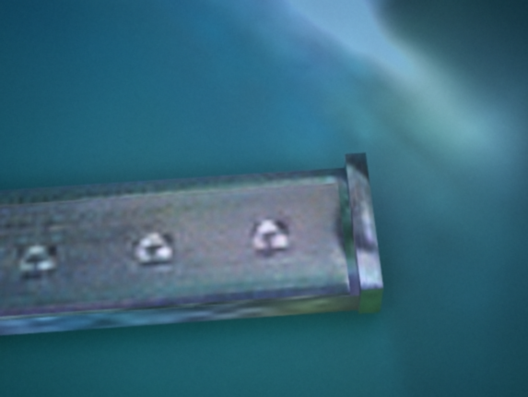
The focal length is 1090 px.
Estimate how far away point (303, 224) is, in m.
0.276
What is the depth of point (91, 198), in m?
0.282
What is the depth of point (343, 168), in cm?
28.7
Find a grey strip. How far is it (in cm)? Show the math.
Pixel: (44, 245)
Opposite edges: (182, 178), (192, 321)
Size in the image = sqrt((192 - 182)^2 + (321 - 178)^2) = 143 px
True size: about 3.9 cm
Depth = focal length * true size / size in the image = 1090 * 3.9 / 143 = 29.7 cm
